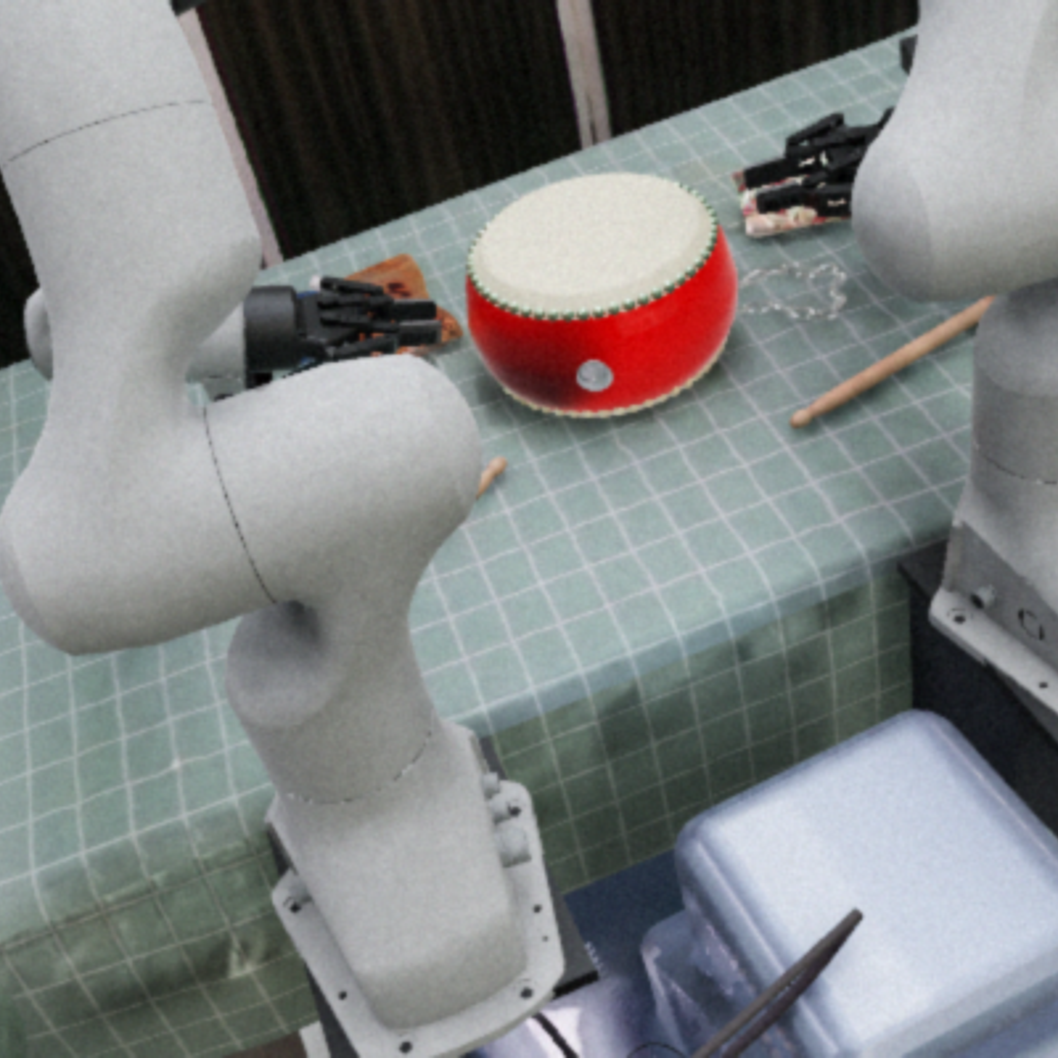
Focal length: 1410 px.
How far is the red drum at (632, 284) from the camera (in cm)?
120.7
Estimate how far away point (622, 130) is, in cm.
193.1
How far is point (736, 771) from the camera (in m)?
1.160
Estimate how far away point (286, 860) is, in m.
0.941
